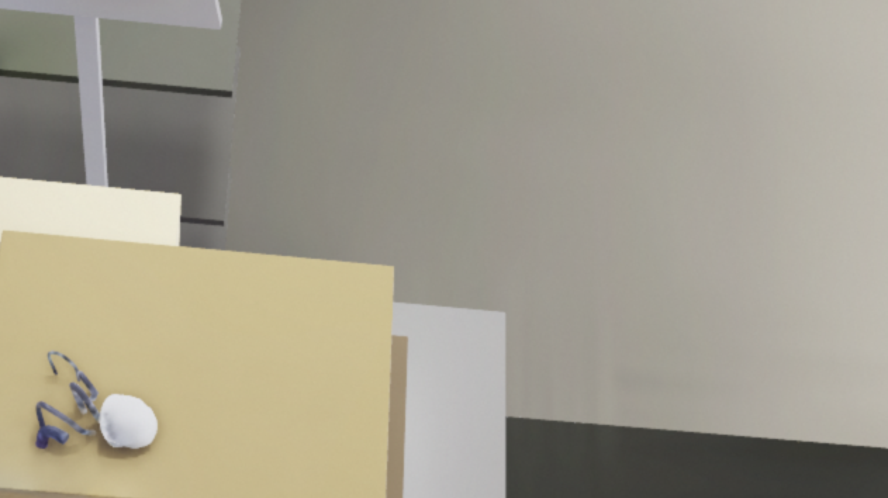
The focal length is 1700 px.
The distance from the camera to the white rounded blob at (116, 424) is 1.9 meters.
